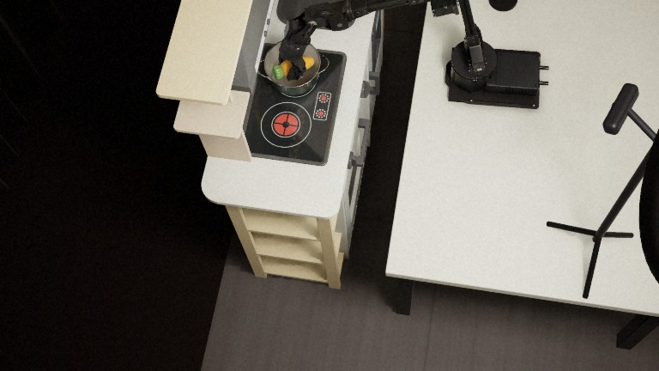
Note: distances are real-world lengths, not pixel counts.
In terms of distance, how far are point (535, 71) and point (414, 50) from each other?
0.655 metres

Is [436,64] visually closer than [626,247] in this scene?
No

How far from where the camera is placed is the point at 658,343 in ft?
7.259

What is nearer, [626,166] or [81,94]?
[626,166]

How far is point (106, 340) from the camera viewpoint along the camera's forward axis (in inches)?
89.98

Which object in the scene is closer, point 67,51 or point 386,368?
point 386,368

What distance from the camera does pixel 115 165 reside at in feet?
8.147

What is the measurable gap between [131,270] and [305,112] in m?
0.766

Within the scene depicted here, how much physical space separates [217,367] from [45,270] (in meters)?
0.545

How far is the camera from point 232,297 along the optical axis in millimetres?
2319

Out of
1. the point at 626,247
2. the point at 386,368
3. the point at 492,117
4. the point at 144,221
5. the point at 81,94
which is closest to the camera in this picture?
the point at 626,247

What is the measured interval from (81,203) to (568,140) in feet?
4.308

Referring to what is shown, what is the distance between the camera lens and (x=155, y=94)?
2566mm

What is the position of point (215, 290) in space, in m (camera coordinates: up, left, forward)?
(-0.276, 0.298, 2.323)

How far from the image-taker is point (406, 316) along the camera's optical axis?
227.4cm

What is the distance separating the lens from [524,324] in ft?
7.382

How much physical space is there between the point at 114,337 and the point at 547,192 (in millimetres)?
1155

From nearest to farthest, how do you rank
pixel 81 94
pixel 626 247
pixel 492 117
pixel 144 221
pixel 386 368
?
pixel 626 247 < pixel 492 117 < pixel 386 368 < pixel 144 221 < pixel 81 94

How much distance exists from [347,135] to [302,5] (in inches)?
15.42

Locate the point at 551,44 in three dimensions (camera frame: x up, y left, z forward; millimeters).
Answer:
(330, -518, 2067)

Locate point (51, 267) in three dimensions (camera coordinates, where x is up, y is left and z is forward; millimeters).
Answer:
(-220, 744, 2373)

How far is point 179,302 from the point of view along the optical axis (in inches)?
91.15

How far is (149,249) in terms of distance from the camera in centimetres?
237.8
